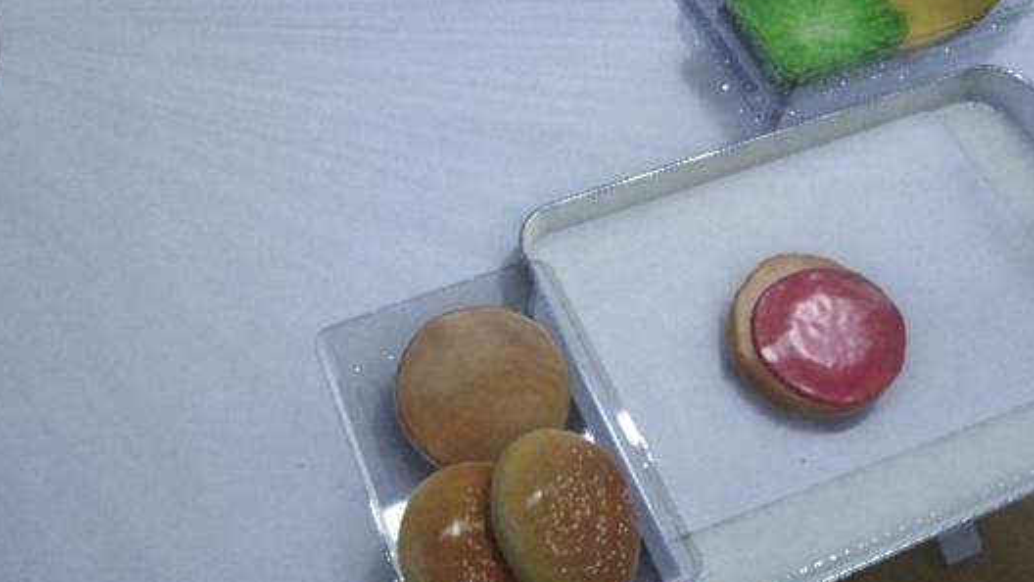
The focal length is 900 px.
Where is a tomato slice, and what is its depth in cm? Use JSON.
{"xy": [845, 355], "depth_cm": 49.8}
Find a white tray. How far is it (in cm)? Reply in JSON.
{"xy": [1001, 449], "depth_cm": 50.4}
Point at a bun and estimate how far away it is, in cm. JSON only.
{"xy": [760, 381], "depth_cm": 50.1}
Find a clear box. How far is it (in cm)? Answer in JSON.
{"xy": [702, 28], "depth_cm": 58.9}
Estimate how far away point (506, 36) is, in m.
0.648
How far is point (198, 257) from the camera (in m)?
0.556
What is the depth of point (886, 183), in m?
0.586
